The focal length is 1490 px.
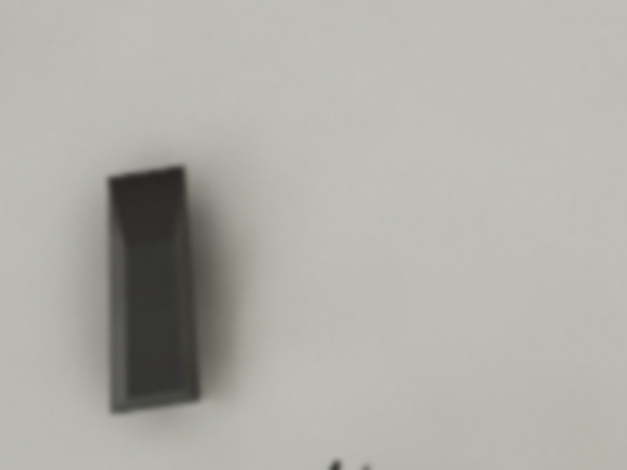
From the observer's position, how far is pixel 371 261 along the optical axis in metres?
0.253

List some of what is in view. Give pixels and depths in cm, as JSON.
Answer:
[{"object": "small rectangular block", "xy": [158, 338], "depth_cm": 23.5}]

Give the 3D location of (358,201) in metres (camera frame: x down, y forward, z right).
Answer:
(-0.006, 0.251, 0.007)

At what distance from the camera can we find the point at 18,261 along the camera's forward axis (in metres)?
0.246

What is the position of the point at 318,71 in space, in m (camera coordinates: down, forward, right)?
(-0.027, 0.244, 0.001)

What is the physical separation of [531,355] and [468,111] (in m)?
0.044

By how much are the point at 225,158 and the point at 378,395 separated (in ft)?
0.162

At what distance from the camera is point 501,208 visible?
0.832ft

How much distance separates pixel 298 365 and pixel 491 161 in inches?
1.85

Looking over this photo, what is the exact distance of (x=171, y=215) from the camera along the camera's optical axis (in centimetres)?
23.6

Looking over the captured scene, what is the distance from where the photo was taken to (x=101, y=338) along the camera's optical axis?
0.824 feet

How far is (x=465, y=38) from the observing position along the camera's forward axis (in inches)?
9.69

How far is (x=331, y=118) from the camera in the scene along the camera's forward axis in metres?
0.247

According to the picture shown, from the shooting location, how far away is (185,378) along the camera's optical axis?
0.783ft
